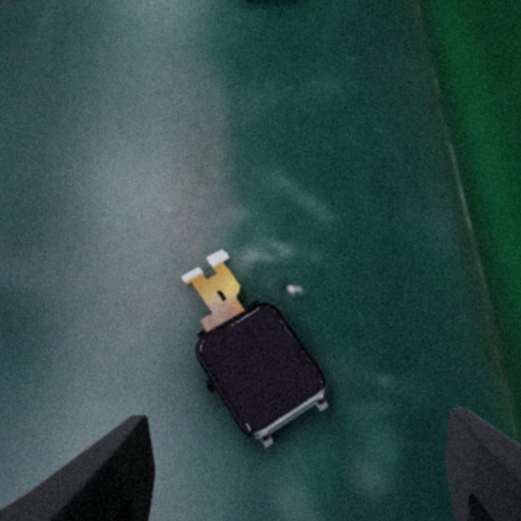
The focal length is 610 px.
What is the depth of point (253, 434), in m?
0.218
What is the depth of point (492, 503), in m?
0.087
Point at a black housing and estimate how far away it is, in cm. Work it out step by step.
Pixel: (318, 401)
Edge pixels: (225, 320), (291, 418)
Size in the image = sqrt((291 - 225)^2 + (418 - 320)^2) = 118 px
Physical size ≈ 4.6 cm
Distance from the camera = focal length * physical size / size in the image = 610 * 4.6 / 118 = 23.8 cm
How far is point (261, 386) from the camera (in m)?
0.226
